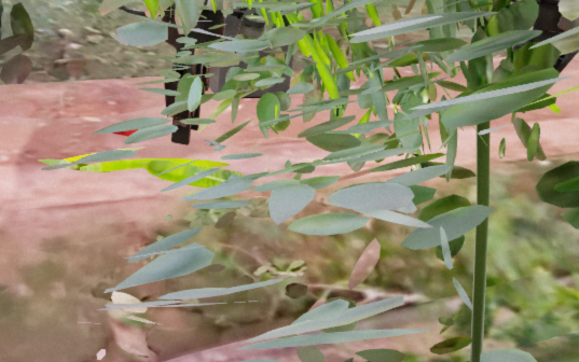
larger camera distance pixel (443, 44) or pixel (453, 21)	Pixel (443, 44)
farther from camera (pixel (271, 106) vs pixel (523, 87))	Pixel (271, 106)
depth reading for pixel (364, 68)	60 centimetres
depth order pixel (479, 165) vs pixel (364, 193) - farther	Pixel (479, 165)
